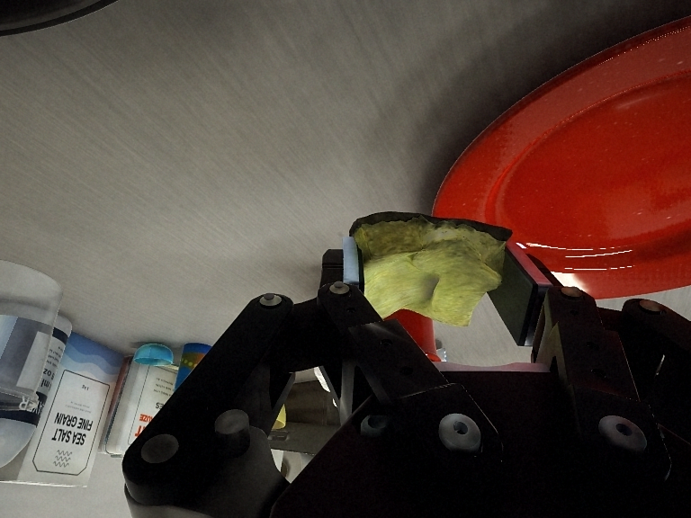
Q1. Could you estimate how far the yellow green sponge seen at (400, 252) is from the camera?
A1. I'd estimate 14.1 cm.

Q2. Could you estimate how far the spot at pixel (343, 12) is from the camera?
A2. I'd estimate 19.2 cm.

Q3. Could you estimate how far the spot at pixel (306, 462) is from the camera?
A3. I'd estimate 88.8 cm.

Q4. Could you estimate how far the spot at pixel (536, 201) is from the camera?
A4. I'd estimate 29.8 cm.

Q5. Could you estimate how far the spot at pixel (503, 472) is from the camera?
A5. I'd estimate 7.4 cm.

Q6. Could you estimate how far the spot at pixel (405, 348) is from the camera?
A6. I'd estimate 9.2 cm.

